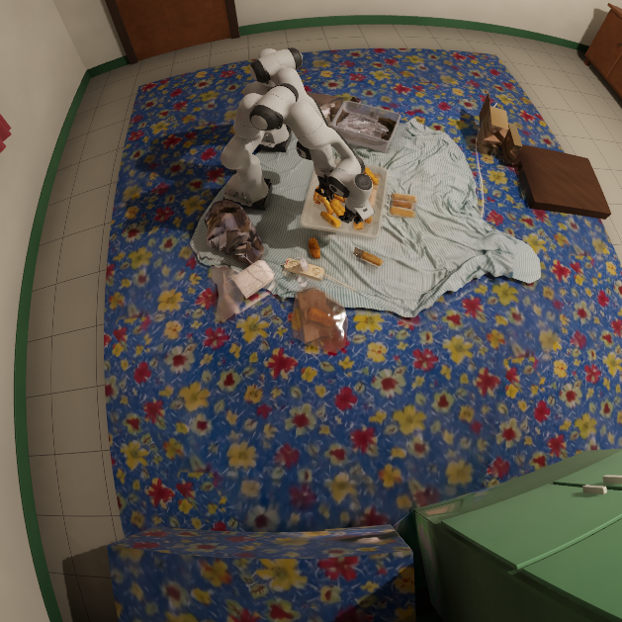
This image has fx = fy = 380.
<question>Which lies at the greater depth: the clear plastic storage box at pixel column 358, row 107 or the crumpled brown cloth at pixel column 221, row 231?</question>
<answer>clear plastic storage box</answer>
<question>distance camera the striped cloth at pixel column 451, row 246
In feet, please. Roughly is fine.</question>
<answer>6</answer>
<question>What's the distance to the clear plastic tray at pixel column 315, row 221 from the camera position, in feet? Roughly is fine.</question>
<answer>6</answer>
